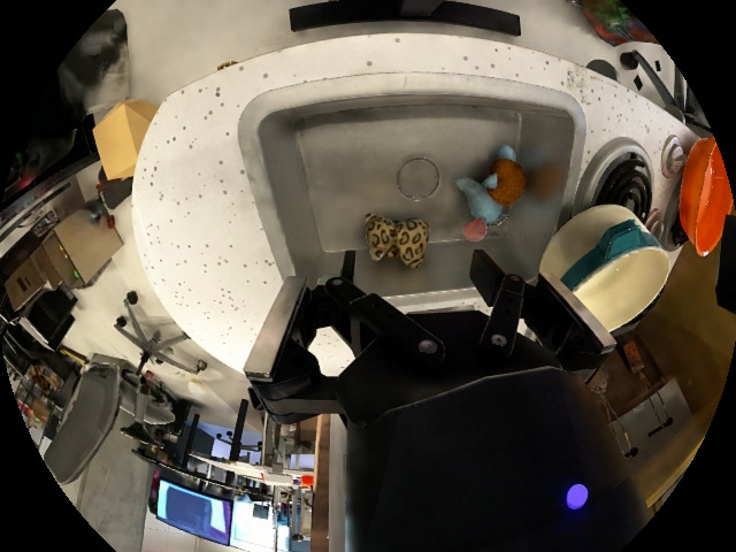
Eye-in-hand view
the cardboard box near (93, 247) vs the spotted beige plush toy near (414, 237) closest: The spotted beige plush toy
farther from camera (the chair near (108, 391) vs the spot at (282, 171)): The chair near (108, 391)
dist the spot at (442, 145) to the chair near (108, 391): 1.431 m
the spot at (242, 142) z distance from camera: 0.136 m
